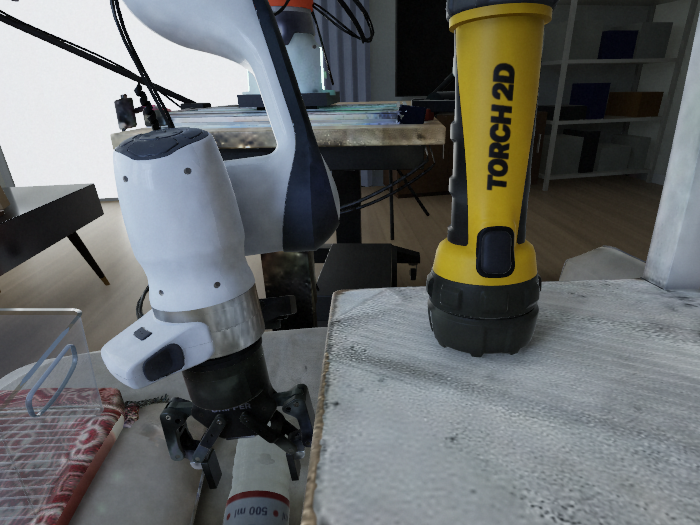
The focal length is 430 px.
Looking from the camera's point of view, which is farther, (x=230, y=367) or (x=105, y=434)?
(x=105, y=434)

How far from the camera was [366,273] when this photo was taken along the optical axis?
4.745 feet

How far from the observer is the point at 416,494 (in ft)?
0.501

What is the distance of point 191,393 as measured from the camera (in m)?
0.386

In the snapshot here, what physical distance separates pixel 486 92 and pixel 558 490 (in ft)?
0.586

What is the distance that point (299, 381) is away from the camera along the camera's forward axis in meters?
0.632

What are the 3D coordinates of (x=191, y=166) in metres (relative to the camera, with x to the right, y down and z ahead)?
(-0.114, -0.068, 0.324)

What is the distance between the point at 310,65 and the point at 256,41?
1.488ft

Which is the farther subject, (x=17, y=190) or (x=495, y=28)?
(x=17, y=190)

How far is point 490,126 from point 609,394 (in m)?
0.145

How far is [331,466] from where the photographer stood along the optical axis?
0.169m

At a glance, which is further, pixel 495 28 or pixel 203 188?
pixel 203 188

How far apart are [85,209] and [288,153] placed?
1740mm

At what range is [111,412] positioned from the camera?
0.475 meters

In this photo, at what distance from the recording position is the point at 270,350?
67.7cm

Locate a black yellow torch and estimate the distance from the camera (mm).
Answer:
(470, 275), 235 mm

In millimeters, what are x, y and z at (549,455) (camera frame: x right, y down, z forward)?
(81, 78, 167)

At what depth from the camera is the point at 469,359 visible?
244mm
